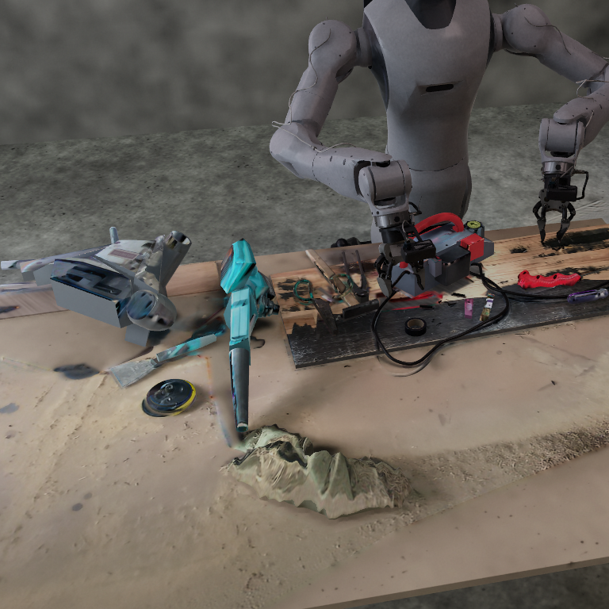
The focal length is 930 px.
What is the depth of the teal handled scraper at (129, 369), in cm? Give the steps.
Real span ≈ 7.7 cm
Edges: (116, 377), (147, 359)
Span in the image = √((147 - 116)² + (377 - 359)²) = 36 px
Depth = focal length · real span / span in the image = 930 · 7.7 / 36 = 198.9 cm
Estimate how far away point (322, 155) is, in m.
2.081
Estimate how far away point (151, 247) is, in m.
2.031
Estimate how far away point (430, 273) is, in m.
2.158
